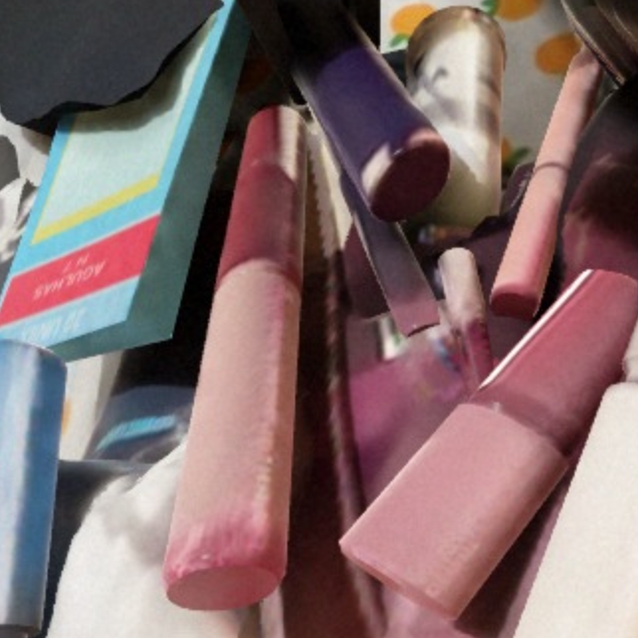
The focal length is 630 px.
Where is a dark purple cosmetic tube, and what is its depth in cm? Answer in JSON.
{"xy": [314, 8], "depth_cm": 16.0}
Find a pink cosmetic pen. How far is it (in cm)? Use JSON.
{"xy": [581, 76], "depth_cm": 15.6}
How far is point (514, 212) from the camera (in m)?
0.132
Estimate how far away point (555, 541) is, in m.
0.070
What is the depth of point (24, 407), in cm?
10.6
